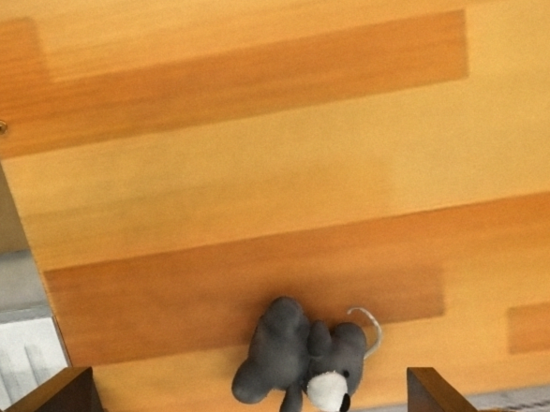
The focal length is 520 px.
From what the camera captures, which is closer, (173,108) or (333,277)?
(173,108)

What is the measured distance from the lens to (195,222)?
0.256m

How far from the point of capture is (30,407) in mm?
112

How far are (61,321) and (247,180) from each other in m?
0.127

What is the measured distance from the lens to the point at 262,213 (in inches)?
9.98

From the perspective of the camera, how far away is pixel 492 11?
21.8 cm

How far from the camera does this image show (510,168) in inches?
9.58

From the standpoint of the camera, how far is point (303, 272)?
0.265 metres

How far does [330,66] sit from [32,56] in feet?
0.440

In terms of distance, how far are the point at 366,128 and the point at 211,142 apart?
0.239ft

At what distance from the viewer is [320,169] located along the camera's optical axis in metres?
0.245

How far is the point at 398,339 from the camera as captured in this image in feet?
0.911

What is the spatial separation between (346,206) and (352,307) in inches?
2.09

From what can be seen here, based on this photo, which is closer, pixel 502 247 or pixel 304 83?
pixel 304 83

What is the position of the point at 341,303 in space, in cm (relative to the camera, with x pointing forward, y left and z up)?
(27.1, -3.4, -5.0)

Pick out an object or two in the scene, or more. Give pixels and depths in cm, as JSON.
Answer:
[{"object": "grey plush toy", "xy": [305, 356], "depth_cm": 25.5}]

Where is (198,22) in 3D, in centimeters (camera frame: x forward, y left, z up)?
(22.2, 3.4, 8.1)
